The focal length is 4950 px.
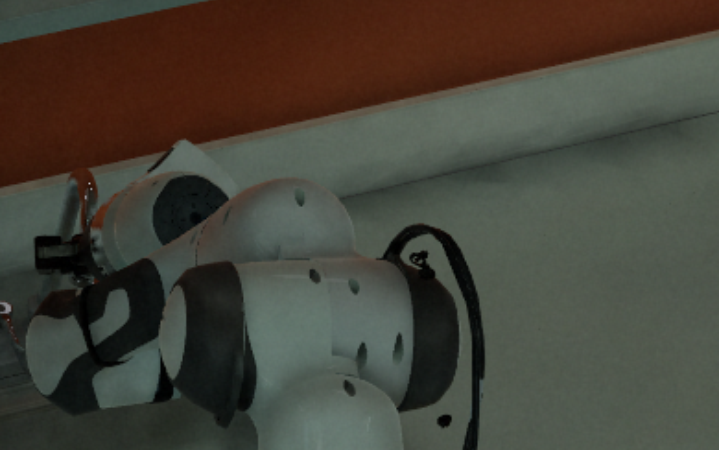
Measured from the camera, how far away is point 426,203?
15.118 feet

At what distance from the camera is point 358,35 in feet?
14.60

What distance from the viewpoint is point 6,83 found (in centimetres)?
425.9

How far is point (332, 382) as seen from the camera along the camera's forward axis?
3485 mm

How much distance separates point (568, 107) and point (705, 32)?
0.507 feet

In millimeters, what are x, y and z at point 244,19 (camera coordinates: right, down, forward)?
(-101, -181, 4355)

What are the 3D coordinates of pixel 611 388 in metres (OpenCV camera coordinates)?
(0.227, 0.147, 4.480)

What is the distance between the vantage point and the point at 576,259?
15.075 ft

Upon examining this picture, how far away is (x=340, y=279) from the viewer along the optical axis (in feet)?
11.64

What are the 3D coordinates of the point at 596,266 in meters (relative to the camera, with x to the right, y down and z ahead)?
(0.219, 0.038, 4.593)

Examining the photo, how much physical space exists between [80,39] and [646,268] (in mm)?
642

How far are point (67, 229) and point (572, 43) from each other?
596 mm

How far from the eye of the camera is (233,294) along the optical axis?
3518mm

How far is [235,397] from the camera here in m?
3.50

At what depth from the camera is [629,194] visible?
4.67 meters
